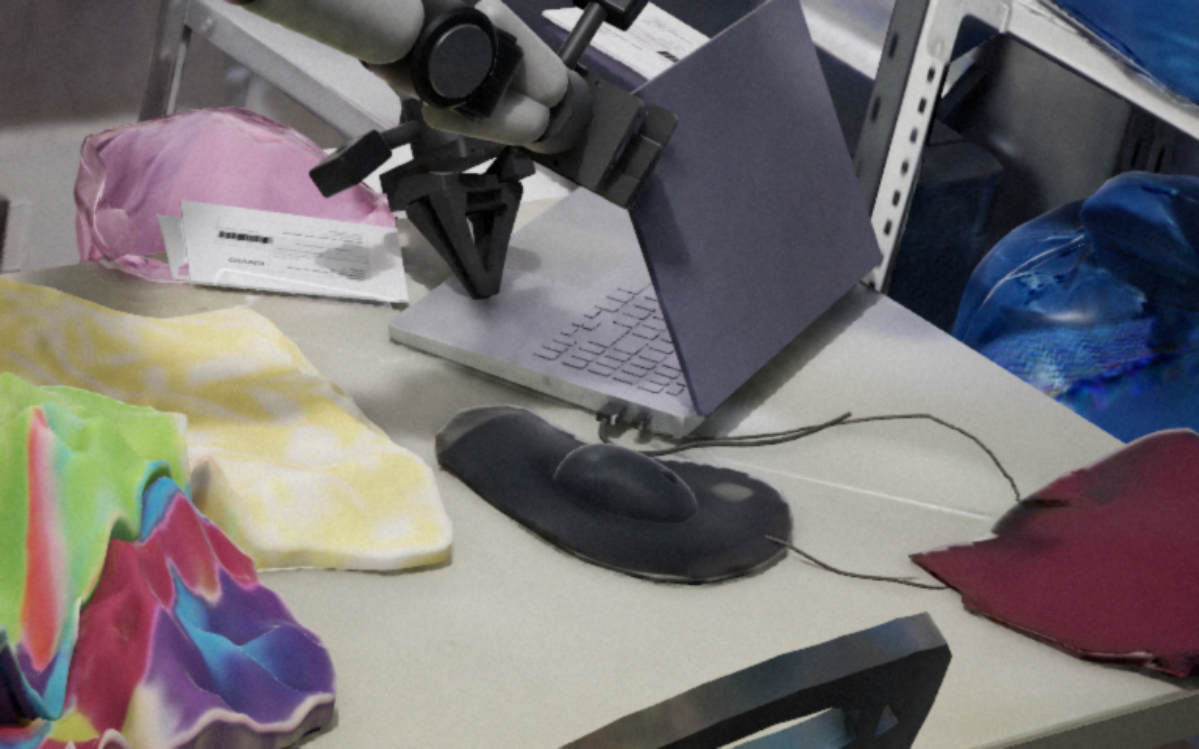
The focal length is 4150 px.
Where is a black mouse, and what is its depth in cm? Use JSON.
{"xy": [586, 472], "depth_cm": 261.2}
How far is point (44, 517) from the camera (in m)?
2.28
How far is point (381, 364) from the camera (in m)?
2.76
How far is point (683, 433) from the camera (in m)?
2.73
